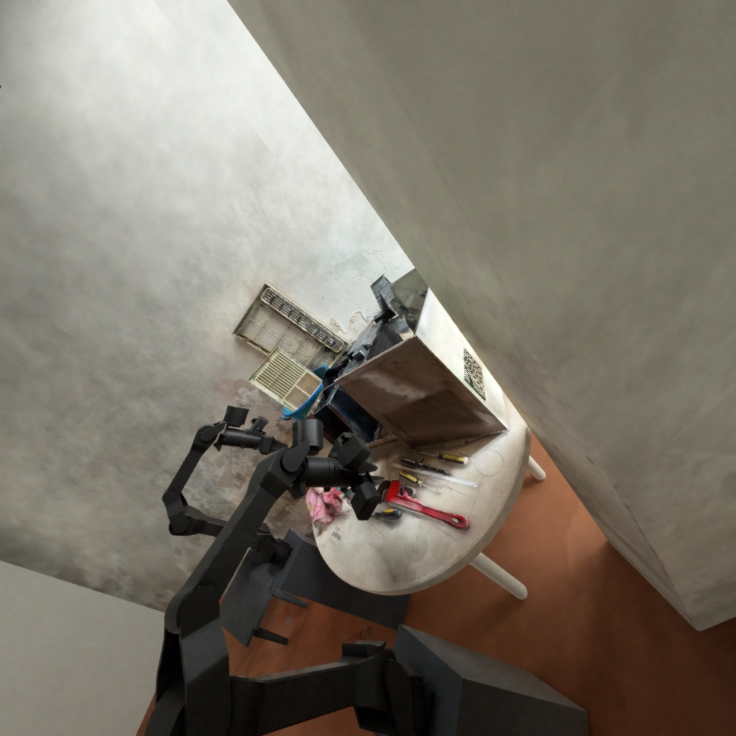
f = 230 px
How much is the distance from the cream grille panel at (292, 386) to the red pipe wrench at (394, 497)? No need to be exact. 71 cm
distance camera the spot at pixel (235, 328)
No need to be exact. 108 cm
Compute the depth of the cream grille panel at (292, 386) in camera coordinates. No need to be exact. 114 cm
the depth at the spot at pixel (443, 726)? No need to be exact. 36 cm
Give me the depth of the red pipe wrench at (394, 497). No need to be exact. 66 cm
